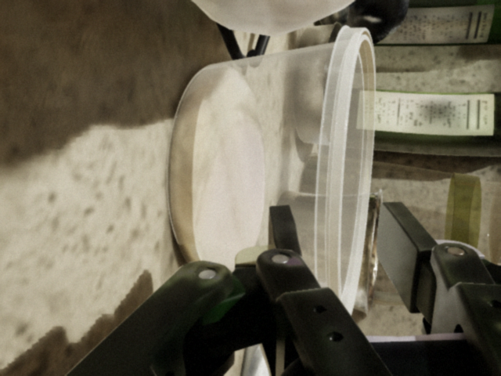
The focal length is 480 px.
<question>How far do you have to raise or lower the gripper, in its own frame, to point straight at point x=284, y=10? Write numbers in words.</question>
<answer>Seventy-three millimetres up</answer>
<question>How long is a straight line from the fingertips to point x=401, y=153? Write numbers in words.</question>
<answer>Four hundred one millimetres</answer>
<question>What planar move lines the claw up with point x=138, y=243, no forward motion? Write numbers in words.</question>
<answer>Seventy-four millimetres left, then fourteen millimetres down</answer>
